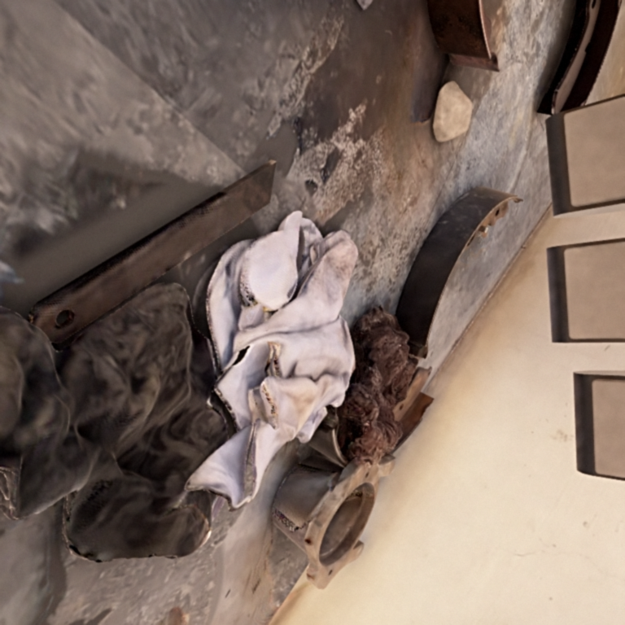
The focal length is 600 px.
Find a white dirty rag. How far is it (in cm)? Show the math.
Pixel: (286, 297)
Opposite edges: (264, 470), (294, 211)
Size in pixels = √((294 − 264)² + (470 − 211)²) = 261 px
Actual size ≈ 15.3 cm
Depth = focal length × actual size ÷ size in pixels = 600 × 15.3 ÷ 261 = 35.2 cm
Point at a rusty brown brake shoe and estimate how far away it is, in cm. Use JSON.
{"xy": [465, 20], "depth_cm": 39.5}
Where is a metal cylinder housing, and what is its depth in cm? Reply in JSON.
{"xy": [321, 504], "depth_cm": 46.3}
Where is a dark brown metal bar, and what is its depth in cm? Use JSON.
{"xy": [235, 202], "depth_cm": 32.2}
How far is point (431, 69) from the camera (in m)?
0.438
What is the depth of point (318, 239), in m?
0.391
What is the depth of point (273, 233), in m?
0.342
